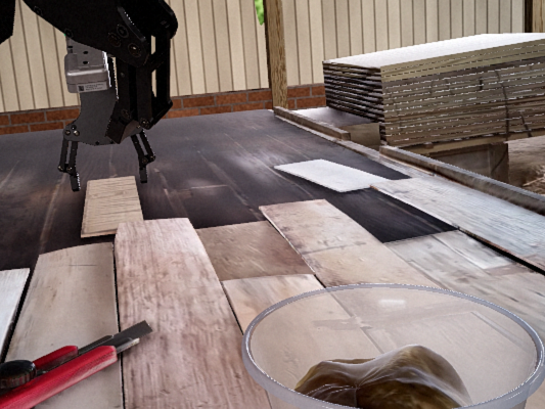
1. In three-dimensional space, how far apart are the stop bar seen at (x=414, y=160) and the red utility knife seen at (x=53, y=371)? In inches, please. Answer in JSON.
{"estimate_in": 25}
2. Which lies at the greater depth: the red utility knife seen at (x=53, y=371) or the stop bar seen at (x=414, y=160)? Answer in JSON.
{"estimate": "stop bar"}
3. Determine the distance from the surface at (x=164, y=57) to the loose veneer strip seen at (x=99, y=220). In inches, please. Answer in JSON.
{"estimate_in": 19}
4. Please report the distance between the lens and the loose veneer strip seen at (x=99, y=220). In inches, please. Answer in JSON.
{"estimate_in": 31}
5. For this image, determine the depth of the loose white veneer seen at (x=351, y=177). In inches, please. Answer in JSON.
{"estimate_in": 36}
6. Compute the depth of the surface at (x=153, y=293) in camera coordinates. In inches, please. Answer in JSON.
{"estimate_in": 21}
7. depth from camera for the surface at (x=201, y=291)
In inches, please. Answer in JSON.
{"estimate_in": 21}
